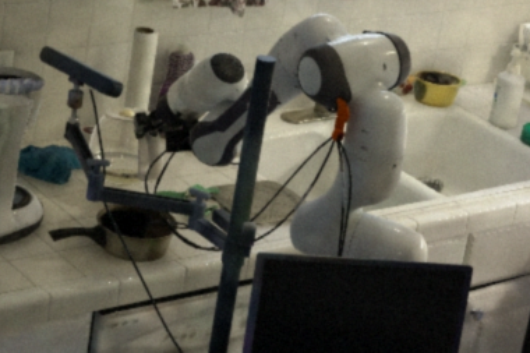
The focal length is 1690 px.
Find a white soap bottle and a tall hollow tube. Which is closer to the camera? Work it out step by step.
White soap bottle: at (505, 88), depth ≈ 433.7 cm
Tall hollow tube: at (138, 52), depth ≈ 379.0 cm
Depths: 379.0 < 433.7
Closer to the camera: tall hollow tube
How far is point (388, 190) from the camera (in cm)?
298.4
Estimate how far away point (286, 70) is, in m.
3.089
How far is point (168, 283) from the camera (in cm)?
333.6
